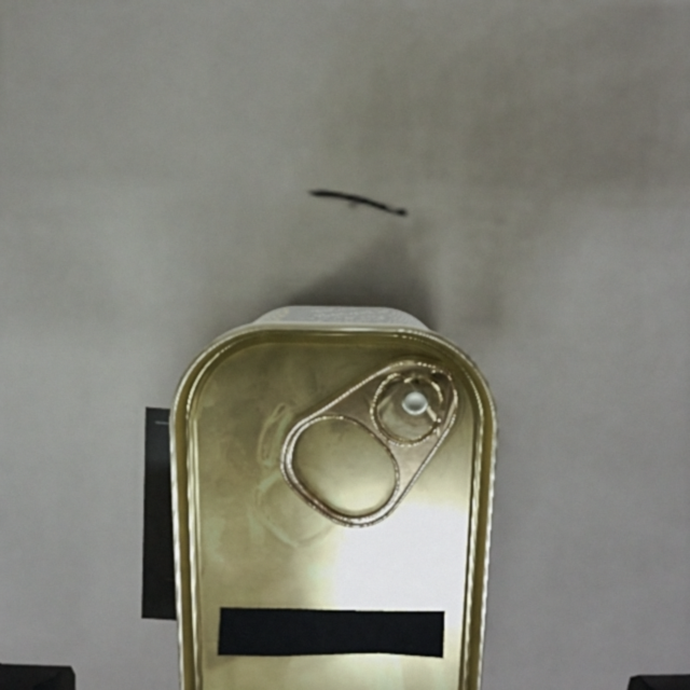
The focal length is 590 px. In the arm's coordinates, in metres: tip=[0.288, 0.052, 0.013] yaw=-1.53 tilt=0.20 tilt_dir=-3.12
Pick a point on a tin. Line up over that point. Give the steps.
Tin: pixel (329, 404)
Spot straight below the gripper: (350, 604)
Gap right in the image ≈ -0.003 m
Gap up in the image ≈ 0.038 m
Image right, in the arm's axes = (cos(yaw), sin(yaw)) = (cos(-1.53), sin(-1.53)) = (0.041, -0.999)
Image up, in the arm's axes = (-sin(yaw), cos(yaw)) = (0.999, 0.041)
Move = gap right × image right + gap up × image up = -0.003 × (0.041, -0.999) + 0.038 × (0.999, 0.041) = (0.038, 0.005) m
Target = tip + move = (0.288, 0.052) + (0.038, 0.005) = (0.326, 0.057) m
Length of the move = √(0.038² + 0.005²) = 0.038 m
Already lined up (within 0.02 m)? 0.038 ≥ 0.02, so no
